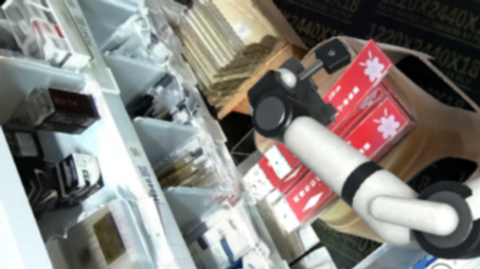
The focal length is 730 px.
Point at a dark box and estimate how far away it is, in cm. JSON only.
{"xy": [42, 113], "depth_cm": 131.0}
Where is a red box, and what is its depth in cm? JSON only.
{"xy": [369, 76], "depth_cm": 119.7}
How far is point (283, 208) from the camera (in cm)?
129.8
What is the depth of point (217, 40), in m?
1.793
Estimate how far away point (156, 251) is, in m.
1.273
